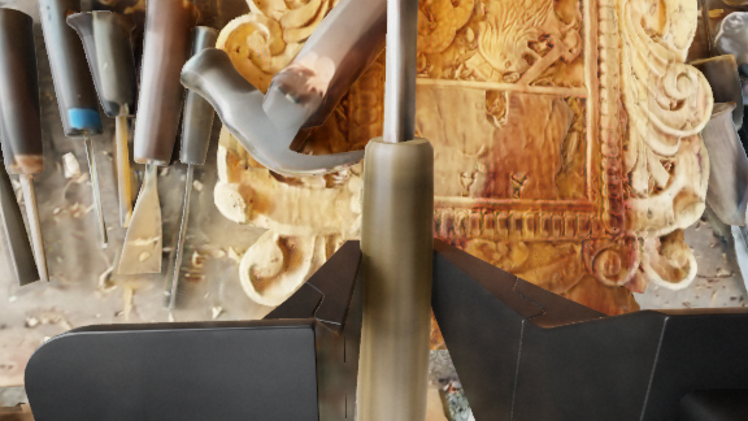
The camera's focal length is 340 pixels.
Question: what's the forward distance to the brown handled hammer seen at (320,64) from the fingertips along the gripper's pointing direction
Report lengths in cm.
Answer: About 12.0 cm.

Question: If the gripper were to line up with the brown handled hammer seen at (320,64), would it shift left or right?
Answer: Left.

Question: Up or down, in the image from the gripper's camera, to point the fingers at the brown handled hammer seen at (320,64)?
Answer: Up.

